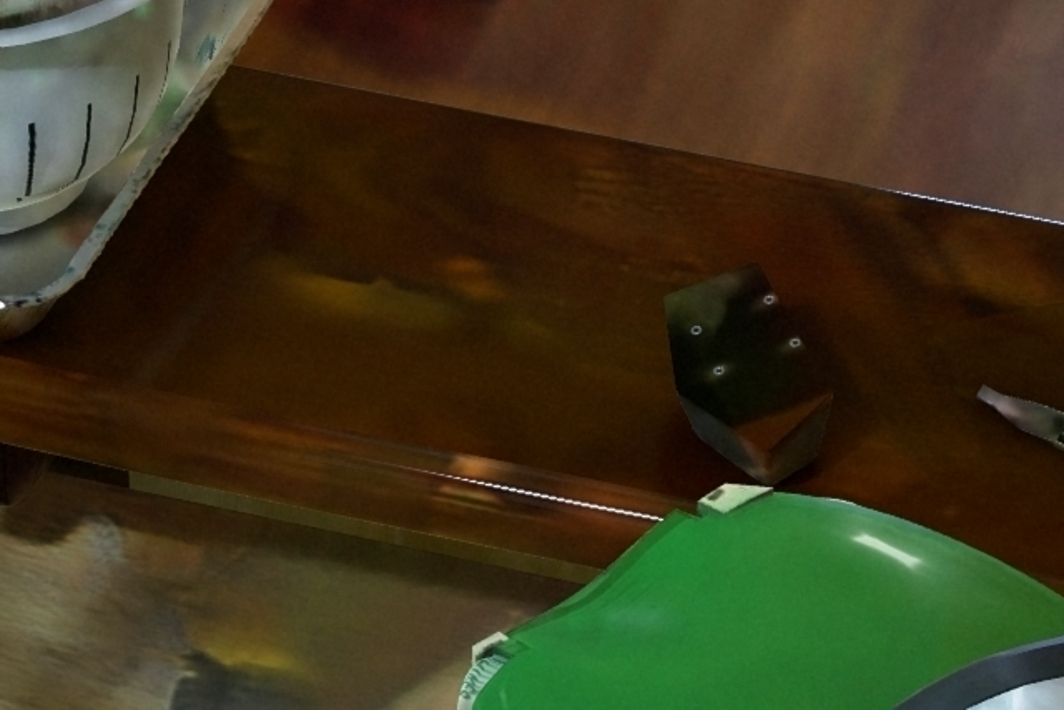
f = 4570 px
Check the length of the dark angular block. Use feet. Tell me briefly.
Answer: From one end to the other, the dark angular block is roughly 0.3 ft.
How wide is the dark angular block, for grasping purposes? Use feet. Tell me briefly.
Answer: To grasp the dark angular block, the gripper must open about 0.2 ft.
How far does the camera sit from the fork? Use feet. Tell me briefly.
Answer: From the lens, the fork is about 6.8 ft away.
